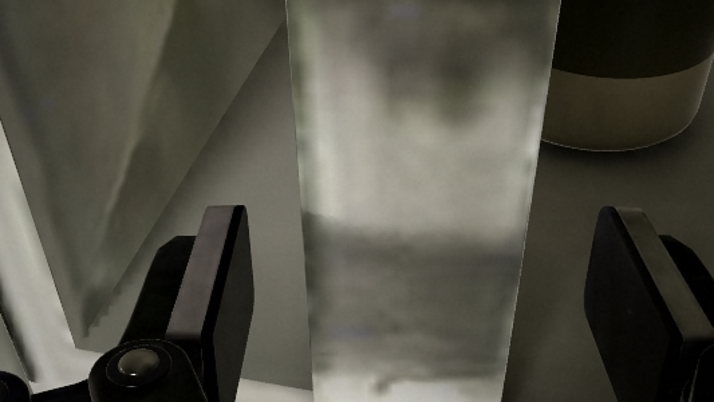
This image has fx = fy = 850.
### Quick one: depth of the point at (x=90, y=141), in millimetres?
212mm

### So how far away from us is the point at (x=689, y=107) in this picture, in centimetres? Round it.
28cm

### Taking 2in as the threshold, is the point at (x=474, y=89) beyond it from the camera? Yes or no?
Yes

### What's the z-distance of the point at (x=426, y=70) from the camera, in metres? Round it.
0.13m

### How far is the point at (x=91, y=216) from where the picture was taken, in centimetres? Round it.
22cm

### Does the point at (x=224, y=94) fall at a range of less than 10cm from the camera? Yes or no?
No

